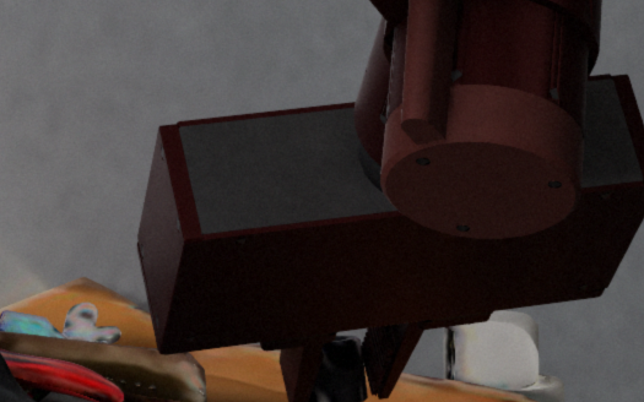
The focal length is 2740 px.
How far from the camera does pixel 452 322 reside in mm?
971

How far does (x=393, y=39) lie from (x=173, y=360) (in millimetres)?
451

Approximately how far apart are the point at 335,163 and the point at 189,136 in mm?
48

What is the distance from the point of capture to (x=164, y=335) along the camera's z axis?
36.26 inches

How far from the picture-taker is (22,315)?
1.326 meters

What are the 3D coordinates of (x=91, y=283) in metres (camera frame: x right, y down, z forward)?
(-0.123, 0.044, 1.471)

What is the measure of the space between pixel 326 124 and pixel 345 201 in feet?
0.095

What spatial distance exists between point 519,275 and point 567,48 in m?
0.221

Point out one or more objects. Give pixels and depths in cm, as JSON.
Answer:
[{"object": "red tool handle", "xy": [81, 387], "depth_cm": 114.5}]

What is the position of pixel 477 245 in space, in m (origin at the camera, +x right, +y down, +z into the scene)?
(0.052, 0.015, 0.912)

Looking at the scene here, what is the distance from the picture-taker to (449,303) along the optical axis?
948 millimetres

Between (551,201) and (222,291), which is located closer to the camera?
(551,201)

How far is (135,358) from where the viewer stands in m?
1.187

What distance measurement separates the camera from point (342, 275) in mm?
910

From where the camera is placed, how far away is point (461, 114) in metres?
0.708

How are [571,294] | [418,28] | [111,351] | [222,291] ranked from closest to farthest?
[418,28] < [222,291] < [571,294] < [111,351]

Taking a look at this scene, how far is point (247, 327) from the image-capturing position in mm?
930

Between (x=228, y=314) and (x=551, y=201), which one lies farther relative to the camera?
(x=228, y=314)
